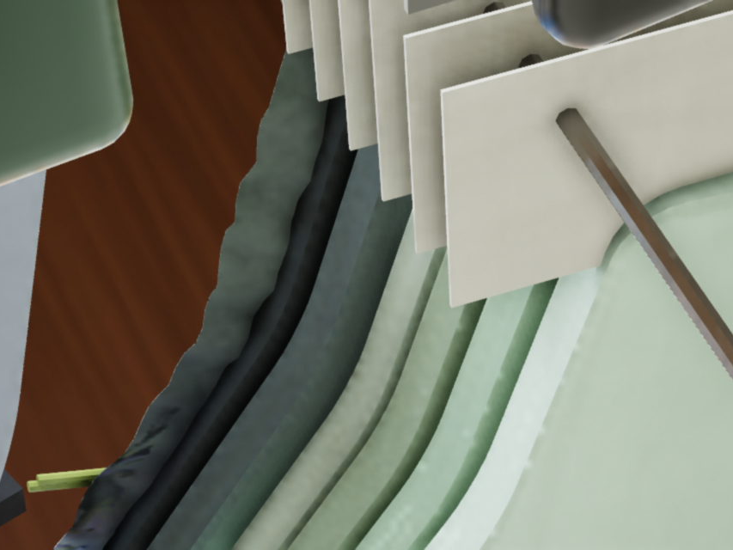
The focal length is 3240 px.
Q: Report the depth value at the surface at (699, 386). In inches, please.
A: approx. 19.7 inches
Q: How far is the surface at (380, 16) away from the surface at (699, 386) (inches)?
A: approx. 3.3 inches
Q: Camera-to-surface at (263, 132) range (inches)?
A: approx. 20.7 inches
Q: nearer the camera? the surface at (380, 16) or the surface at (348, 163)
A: the surface at (380, 16)
